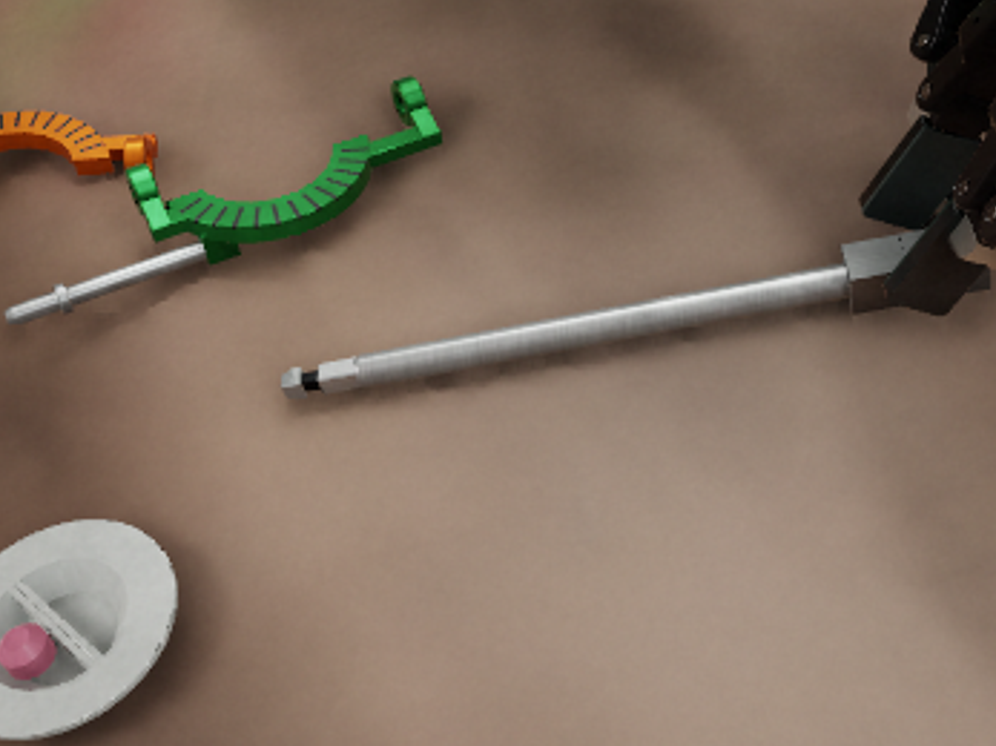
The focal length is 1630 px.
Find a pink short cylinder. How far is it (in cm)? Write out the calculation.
Position in the image: (35, 649)
Endpoints: (6, 631), (45, 671)
Apparent span = sqrt((45 - 6)**2 + (671 - 631)**2) = 56 px
Real span ~ 1.6 cm
Depth = focal length * real span / apparent span = 1630 * 1.6 / 56 = 46.6 cm
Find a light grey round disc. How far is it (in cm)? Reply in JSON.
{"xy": [58, 586], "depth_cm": 49.5}
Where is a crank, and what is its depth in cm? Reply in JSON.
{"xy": [403, 365], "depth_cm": 51.9}
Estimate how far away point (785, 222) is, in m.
0.55
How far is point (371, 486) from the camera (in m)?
0.50
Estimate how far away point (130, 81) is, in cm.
67.7
